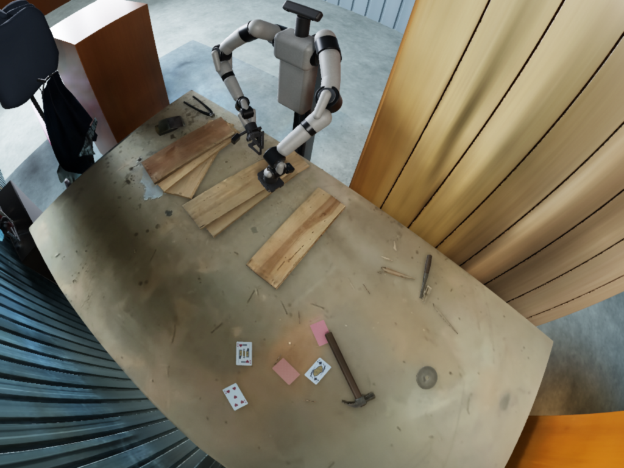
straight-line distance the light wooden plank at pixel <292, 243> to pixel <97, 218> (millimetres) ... 919
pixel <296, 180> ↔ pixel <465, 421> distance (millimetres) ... 1292
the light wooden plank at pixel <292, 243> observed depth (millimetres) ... 1261
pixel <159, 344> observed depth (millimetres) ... 1023
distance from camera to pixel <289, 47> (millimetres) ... 1122
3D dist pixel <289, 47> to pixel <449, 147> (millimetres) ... 749
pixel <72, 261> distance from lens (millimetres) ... 1103
